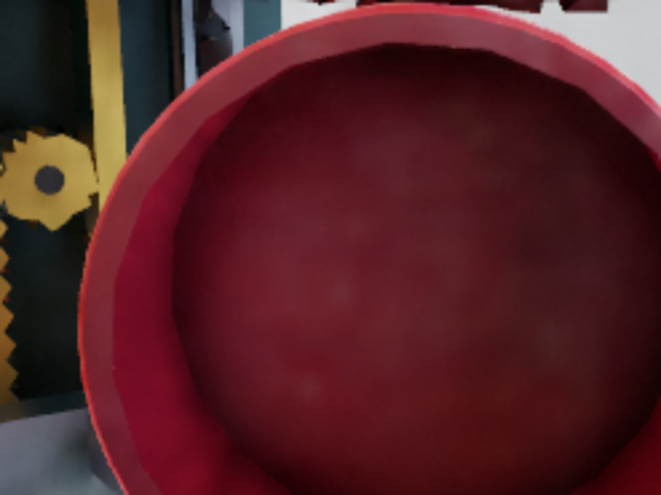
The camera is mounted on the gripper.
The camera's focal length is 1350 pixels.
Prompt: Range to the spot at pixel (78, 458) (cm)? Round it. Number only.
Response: 14

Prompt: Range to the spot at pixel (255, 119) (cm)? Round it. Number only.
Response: 9

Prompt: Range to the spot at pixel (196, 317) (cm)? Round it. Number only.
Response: 10

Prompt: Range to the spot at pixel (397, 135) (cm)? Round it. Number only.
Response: 9

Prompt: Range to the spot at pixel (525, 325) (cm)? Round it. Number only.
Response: 10

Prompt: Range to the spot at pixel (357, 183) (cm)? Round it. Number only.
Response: 10

